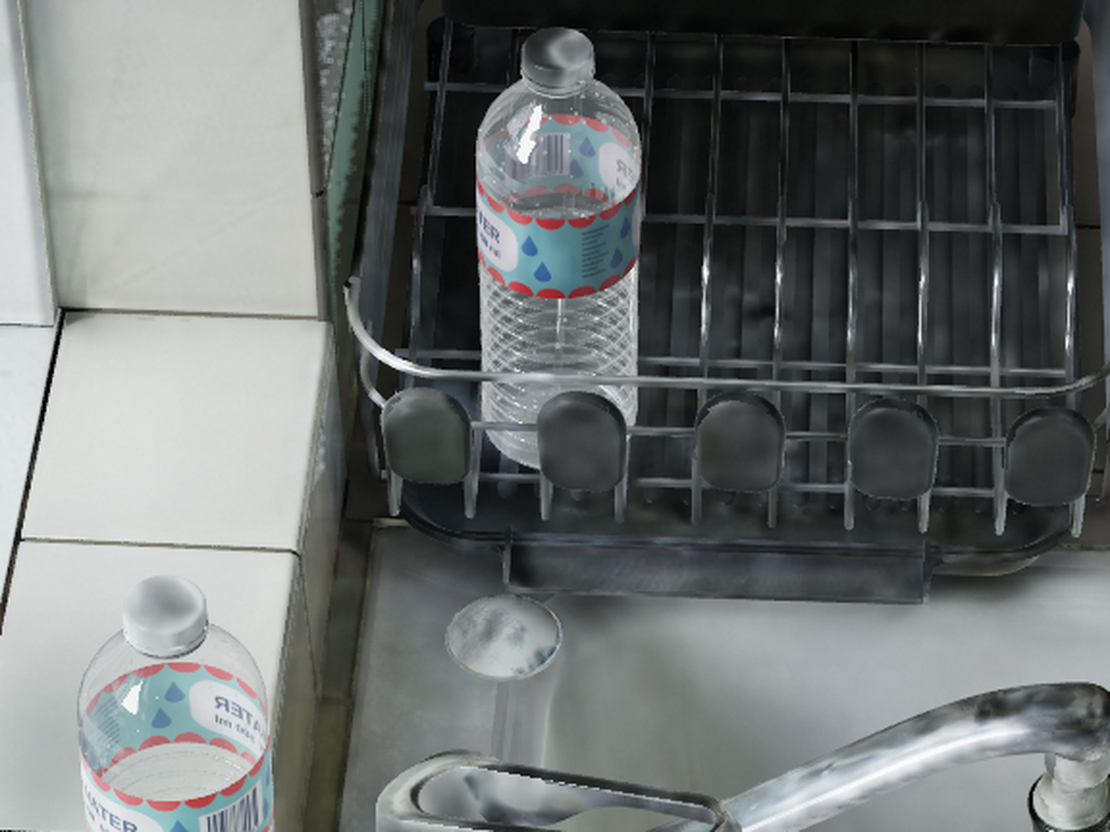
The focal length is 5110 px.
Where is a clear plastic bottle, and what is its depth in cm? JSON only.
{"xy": [565, 156], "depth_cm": 196.1}
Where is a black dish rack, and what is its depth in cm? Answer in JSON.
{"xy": [877, 436], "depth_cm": 199.3}
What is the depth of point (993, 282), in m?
2.128
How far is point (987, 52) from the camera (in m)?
2.277
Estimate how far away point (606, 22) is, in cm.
227.5
